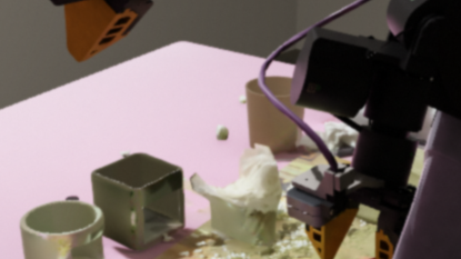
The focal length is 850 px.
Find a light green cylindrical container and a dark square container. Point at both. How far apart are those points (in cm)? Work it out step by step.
Light green cylindrical container: at (69, 225), depth ≈ 87.4 cm
Dark square container: at (154, 197), depth ≈ 90.4 cm
Offset across the image ≈ 8.9 cm
Depth offset = 90.4 − 87.4 = 3.0 cm
Straight-line distance = √(offset across the image² + depth offset²) = √(8.9² + 3.0²) = 9.4 cm
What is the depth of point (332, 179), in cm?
72.3
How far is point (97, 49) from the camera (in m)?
0.53
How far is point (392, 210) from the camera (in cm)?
76.0
